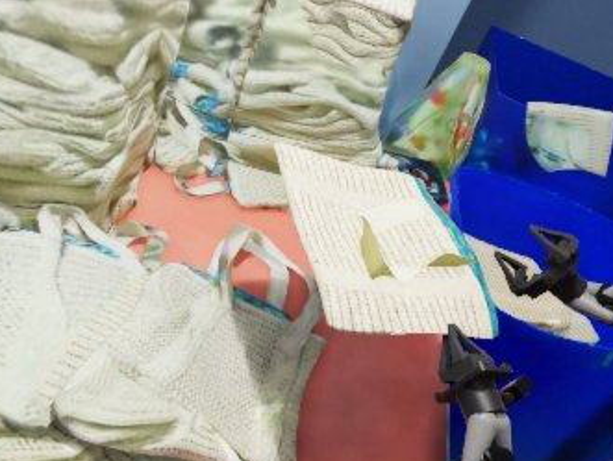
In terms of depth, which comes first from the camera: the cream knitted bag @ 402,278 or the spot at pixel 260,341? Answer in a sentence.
Pretty sure it's the cream knitted bag @ 402,278.

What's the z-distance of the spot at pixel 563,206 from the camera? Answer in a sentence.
It's 2.03 meters away.

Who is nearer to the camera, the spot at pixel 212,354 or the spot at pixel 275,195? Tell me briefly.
The spot at pixel 212,354, I think.

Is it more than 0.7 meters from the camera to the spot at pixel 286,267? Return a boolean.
true

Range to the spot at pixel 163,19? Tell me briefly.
Looks like 1.27 meters.

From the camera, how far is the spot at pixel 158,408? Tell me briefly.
Looks like 0.88 meters.

